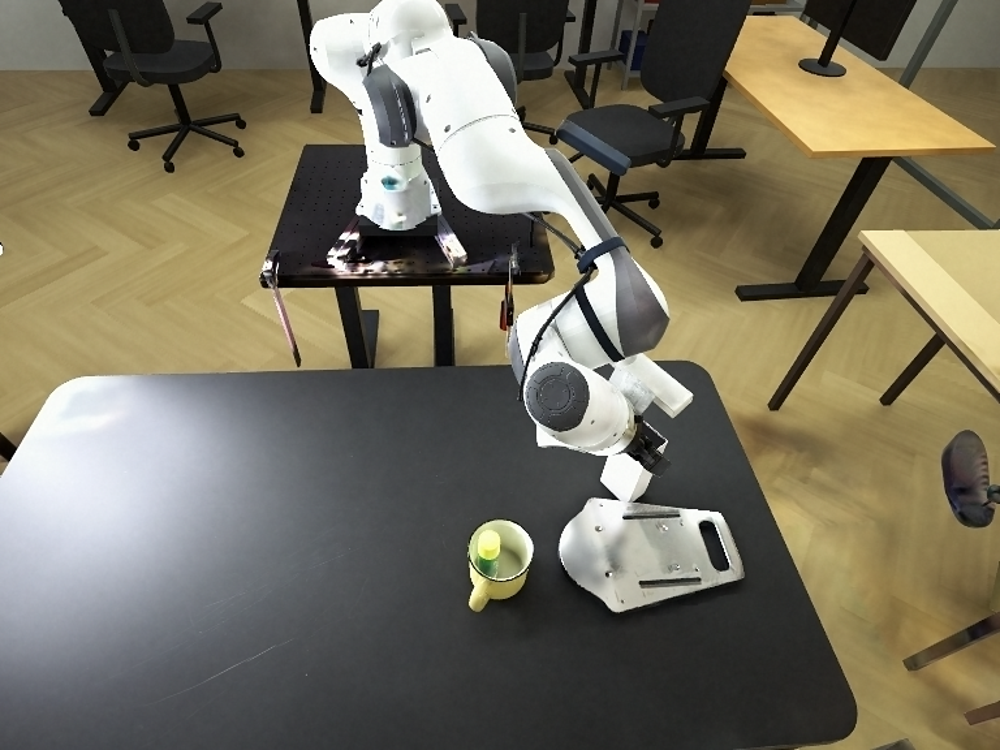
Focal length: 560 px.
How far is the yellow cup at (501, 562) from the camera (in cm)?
80.5
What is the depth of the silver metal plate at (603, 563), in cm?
87.5
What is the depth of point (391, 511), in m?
0.926
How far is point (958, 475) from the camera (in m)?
1.359
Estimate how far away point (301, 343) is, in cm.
220.1
